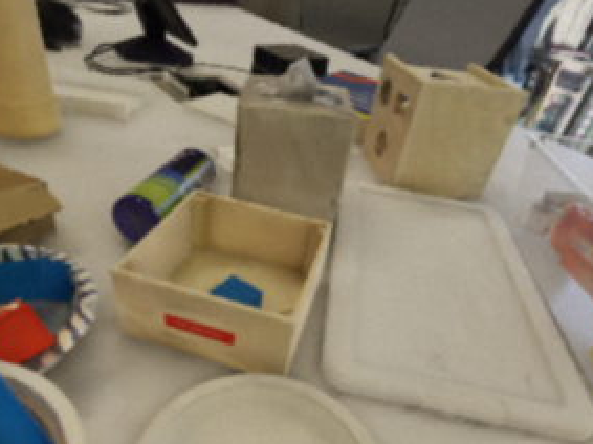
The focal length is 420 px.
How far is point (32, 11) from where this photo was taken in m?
0.524

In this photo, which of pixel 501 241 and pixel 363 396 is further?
pixel 501 241

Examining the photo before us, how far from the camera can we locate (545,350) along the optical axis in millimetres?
342

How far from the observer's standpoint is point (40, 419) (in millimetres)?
191

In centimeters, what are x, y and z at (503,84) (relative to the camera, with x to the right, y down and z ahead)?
(26.1, -16.4, 57.0)

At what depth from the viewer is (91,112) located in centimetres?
65.9

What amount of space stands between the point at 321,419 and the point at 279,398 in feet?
0.100

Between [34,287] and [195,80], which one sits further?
[195,80]

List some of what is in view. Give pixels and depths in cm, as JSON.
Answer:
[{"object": "small wooden box", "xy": [200, 256], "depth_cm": 39.6}, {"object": "white lid", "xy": [470, 315], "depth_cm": 37.6}]

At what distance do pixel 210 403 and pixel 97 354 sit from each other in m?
0.097

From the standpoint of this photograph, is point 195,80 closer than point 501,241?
No

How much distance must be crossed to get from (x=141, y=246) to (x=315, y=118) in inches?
7.61

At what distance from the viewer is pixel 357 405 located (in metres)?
0.282

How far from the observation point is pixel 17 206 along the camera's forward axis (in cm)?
35.0

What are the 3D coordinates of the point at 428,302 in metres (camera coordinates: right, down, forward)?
(0.121, 0.079, 0.382)

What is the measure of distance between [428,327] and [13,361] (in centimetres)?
30.4

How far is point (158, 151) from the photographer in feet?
1.934

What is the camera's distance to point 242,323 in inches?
10.55
